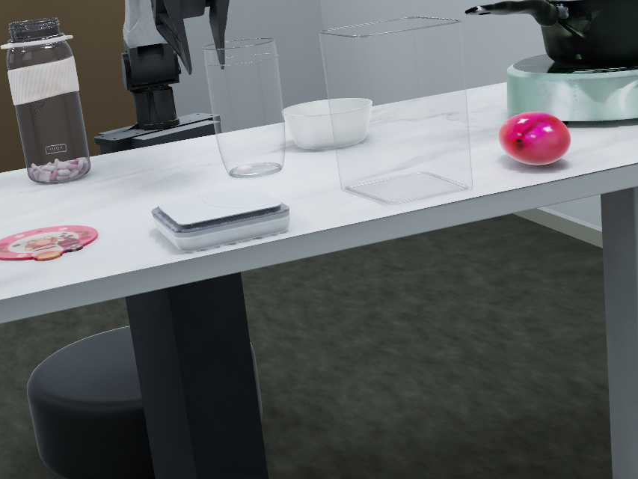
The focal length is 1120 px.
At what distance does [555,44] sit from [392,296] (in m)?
1.661

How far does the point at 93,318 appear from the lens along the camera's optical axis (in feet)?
10.312

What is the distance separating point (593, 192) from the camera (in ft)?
3.835

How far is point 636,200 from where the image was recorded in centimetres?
146.1

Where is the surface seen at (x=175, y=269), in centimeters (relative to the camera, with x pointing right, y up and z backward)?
(-13.2, -2.7, -102.4)

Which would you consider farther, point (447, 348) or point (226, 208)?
point (447, 348)

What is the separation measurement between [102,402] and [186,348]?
1.065 feet

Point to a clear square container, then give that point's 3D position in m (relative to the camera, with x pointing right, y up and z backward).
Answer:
(405, 144), at (0.085, 0.094, -1.098)

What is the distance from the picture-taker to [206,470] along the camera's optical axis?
1827 millimetres

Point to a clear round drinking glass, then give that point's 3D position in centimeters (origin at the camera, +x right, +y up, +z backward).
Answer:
(250, 144), at (-7.9, 11.0, -129.1)

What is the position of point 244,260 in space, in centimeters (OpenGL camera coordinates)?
(-7.0, -2.0, -104.7)

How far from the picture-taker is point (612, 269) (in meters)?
1.540

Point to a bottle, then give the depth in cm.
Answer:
(51, 60), 136.8 cm

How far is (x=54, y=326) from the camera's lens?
3111 mm

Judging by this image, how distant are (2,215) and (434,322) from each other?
1692mm

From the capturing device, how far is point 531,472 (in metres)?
2.027

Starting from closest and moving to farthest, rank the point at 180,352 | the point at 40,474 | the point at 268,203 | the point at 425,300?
the point at 268,203
the point at 180,352
the point at 40,474
the point at 425,300

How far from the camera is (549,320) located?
274.2 cm

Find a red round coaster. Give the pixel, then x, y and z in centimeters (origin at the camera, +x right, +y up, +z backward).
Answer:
(43, 246), at (-27.3, -0.7, -110.1)

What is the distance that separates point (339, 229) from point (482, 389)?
140.3cm

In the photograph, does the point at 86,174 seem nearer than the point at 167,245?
No
